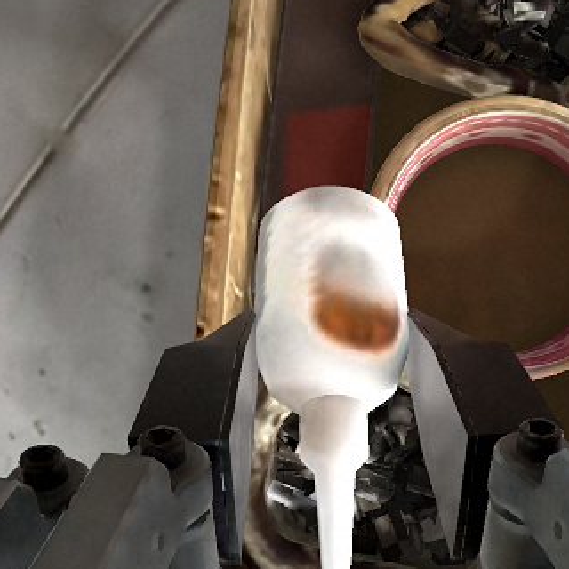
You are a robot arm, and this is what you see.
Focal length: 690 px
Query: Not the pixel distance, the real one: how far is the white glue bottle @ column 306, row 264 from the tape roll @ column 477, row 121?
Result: 105 millimetres
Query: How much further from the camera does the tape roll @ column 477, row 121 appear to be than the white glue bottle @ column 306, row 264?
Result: 77 millimetres
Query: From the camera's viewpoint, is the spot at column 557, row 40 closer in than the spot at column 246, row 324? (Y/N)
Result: N
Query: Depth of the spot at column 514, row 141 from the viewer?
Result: 228 millimetres
